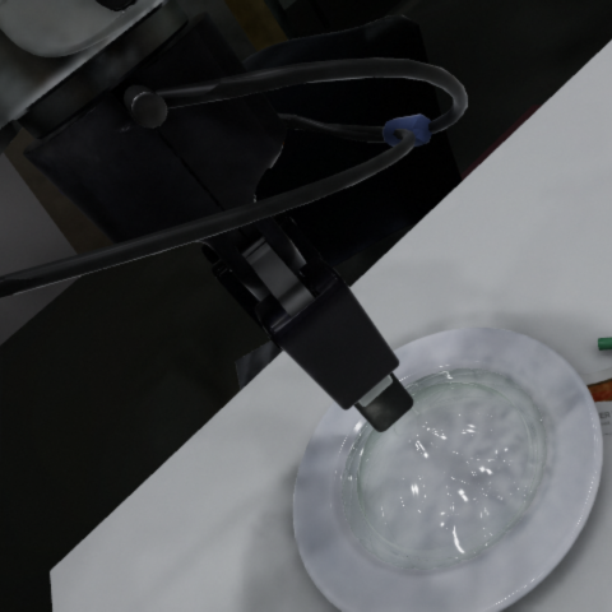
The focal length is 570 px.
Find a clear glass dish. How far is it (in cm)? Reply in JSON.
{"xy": [399, 508], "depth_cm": 28.9}
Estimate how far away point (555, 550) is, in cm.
25.2
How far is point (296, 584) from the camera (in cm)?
32.5
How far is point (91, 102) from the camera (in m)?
0.162
